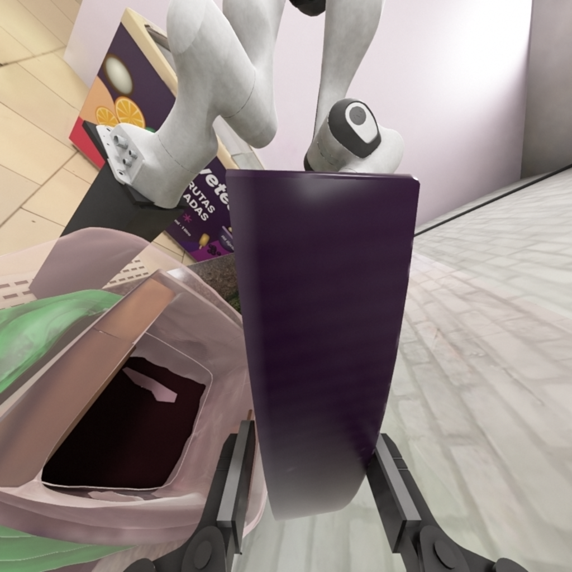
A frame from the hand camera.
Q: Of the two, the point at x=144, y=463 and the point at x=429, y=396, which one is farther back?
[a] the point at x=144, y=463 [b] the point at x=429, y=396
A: [b]
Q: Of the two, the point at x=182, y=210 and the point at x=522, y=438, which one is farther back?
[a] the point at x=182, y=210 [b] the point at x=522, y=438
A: [a]
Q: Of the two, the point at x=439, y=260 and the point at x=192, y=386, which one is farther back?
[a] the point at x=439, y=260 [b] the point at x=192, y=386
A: [a]
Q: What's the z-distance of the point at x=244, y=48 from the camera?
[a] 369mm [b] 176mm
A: [a]
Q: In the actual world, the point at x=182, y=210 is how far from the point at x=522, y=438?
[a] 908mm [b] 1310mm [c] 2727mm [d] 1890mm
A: [a]
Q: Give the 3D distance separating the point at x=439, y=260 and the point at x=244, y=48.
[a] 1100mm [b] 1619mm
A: [a]
